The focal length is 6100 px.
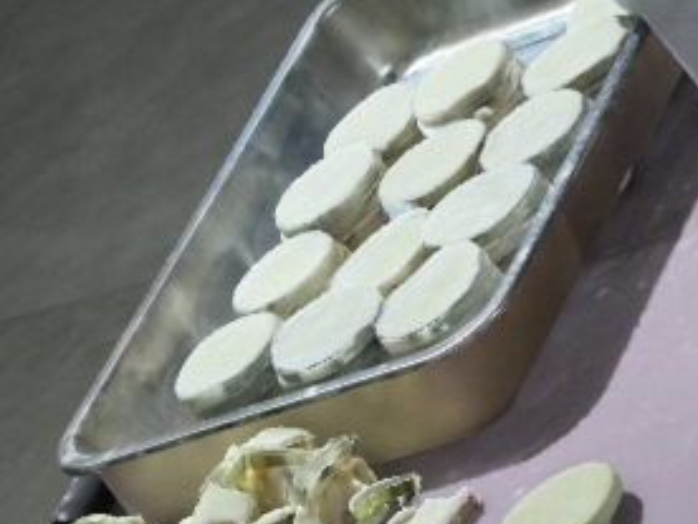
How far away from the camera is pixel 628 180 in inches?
136.78

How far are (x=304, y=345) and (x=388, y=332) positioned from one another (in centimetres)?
6.0

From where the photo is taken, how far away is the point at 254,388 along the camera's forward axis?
340.4cm

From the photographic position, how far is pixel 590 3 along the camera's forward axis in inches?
142.39

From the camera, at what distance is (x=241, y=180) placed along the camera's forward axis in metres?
3.665

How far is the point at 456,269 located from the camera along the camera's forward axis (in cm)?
334.9

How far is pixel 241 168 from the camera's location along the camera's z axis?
366.9 centimetres

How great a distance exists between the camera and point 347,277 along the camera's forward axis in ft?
11.320

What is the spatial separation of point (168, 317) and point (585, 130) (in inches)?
12.35

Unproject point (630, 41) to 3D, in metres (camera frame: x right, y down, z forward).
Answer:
(0.160, -0.125, 3.463)

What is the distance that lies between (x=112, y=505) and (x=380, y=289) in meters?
0.229

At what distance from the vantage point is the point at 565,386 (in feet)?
10.888

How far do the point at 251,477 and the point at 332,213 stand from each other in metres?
0.242

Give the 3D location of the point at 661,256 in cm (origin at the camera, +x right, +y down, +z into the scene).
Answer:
(17.3, -0.3, 337.3)

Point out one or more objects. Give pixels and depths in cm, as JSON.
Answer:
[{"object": "dough scrap", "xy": [228, 512], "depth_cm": 329.8}, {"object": "dough round", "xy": [324, 343], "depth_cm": 336.9}]

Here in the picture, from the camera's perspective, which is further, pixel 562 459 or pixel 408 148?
pixel 408 148

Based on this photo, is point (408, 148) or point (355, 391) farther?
point (408, 148)
